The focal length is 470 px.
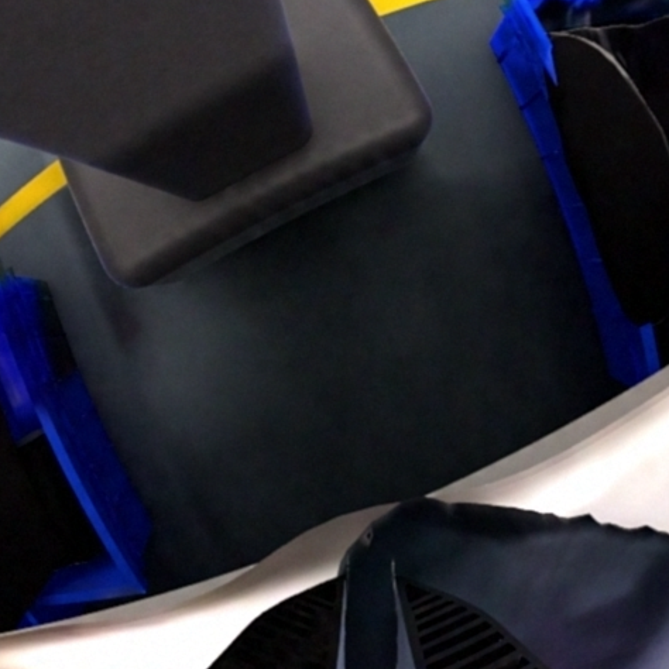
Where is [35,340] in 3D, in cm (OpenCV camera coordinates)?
(-50.9, 0.6, 68.8)

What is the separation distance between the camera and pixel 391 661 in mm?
68

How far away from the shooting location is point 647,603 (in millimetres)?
88

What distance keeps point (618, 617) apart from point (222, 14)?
0.284 m

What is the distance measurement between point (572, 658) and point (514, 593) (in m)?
0.042

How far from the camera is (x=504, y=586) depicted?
0.080 m

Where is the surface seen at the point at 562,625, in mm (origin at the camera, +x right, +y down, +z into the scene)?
(55, 70, 88)

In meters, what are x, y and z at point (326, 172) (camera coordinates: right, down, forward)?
(-0.010, -0.192, 0.534)

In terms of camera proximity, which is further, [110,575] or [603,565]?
[110,575]

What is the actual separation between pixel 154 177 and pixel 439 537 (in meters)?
0.379

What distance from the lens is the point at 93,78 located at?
187 millimetres

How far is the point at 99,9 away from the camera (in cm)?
14.1

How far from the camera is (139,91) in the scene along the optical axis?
0.733 ft

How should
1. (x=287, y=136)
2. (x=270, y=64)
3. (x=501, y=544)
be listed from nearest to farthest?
(x=501, y=544)
(x=270, y=64)
(x=287, y=136)

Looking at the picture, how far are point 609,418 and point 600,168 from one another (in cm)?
58.8

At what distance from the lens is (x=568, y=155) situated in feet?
1.879

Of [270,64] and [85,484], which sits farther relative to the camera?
[85,484]

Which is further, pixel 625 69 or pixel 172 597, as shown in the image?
pixel 625 69

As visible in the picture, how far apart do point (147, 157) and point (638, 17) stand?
3.284 feet

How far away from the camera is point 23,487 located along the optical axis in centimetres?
64.2

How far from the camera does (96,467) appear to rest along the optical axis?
2.481 ft

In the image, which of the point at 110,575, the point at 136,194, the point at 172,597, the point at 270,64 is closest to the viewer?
the point at 172,597

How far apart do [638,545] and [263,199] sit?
0.521 m
